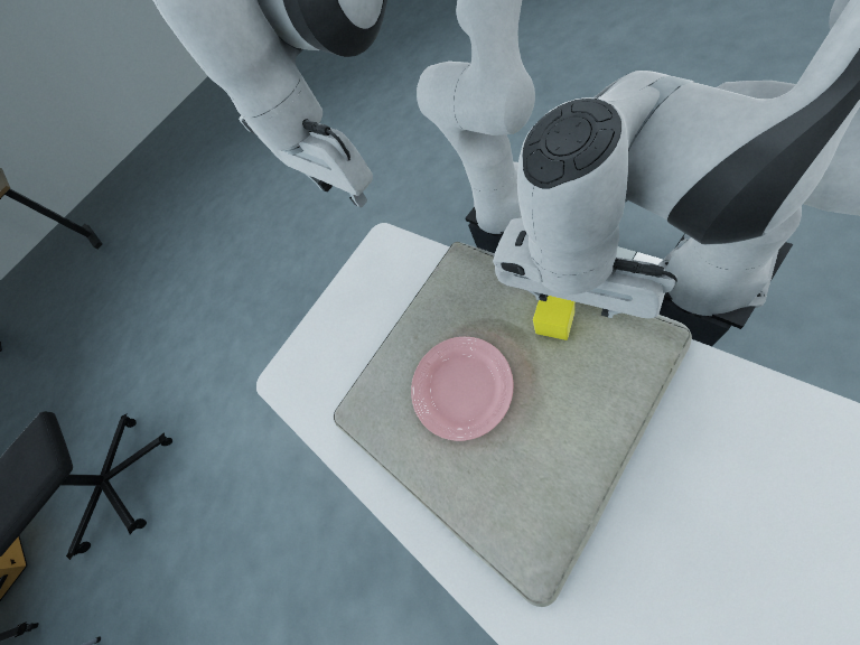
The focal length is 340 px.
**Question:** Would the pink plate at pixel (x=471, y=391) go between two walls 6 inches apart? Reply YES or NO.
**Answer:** NO

